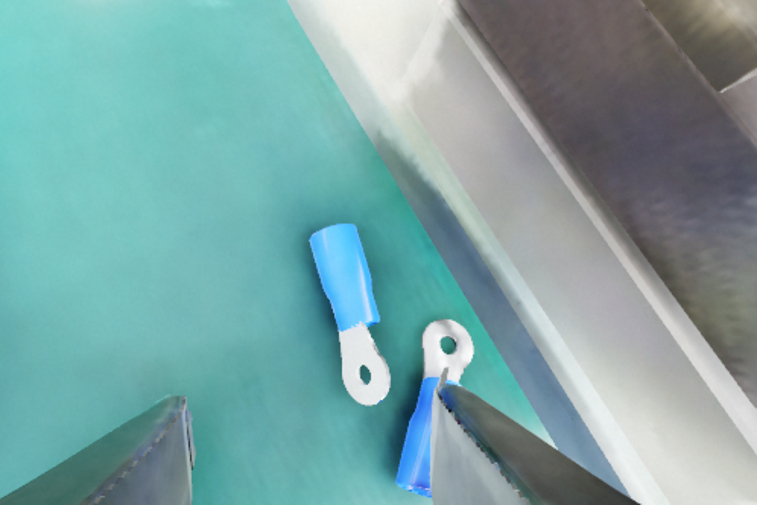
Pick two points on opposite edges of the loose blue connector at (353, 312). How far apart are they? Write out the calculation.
Physical size ~ 4.3 cm
Edges: (332, 225), (375, 403)
Apparent size = sqrt((375 - 332)**2 + (403 - 225)**2) = 183 px
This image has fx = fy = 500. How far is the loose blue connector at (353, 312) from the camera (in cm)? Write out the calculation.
Depth = focal length * physical size / apparent size = 500 * 4.3 / 183 = 11.7 cm
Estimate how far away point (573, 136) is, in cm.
9.9
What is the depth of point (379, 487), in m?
0.12
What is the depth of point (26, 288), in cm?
11.5
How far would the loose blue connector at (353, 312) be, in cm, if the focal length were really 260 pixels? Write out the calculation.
Depth = focal length * physical size / apparent size = 260 * 4.3 / 183 = 6.1 cm
